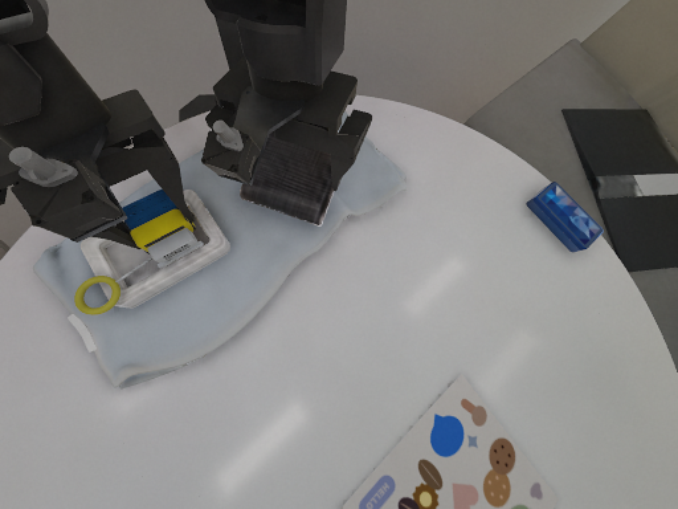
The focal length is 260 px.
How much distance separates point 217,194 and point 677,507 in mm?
609

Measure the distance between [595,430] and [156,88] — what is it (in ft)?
5.443

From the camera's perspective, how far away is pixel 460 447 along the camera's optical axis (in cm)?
26.9

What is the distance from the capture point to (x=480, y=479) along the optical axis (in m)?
0.264

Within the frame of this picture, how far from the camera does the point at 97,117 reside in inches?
6.41

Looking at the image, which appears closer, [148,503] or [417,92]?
[148,503]

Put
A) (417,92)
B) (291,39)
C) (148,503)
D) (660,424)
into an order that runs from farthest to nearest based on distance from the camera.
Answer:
(417,92) > (660,424) > (148,503) > (291,39)

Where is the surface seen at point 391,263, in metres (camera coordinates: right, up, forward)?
(0.064, -0.010, 0.318)

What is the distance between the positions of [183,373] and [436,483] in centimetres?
27.2

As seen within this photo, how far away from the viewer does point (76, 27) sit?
3.857 ft

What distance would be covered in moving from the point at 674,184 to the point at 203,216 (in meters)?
1.152

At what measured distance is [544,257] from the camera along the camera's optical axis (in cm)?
34.9

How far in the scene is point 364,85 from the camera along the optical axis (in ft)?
4.276

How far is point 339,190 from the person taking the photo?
32.3cm

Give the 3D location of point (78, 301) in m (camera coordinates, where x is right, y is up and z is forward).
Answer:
(-0.226, -0.041, 0.226)

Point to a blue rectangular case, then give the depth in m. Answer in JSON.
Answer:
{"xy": [571, 224], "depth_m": 0.345}

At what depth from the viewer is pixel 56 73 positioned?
0.465 feet

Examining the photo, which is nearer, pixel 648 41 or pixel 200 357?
pixel 200 357
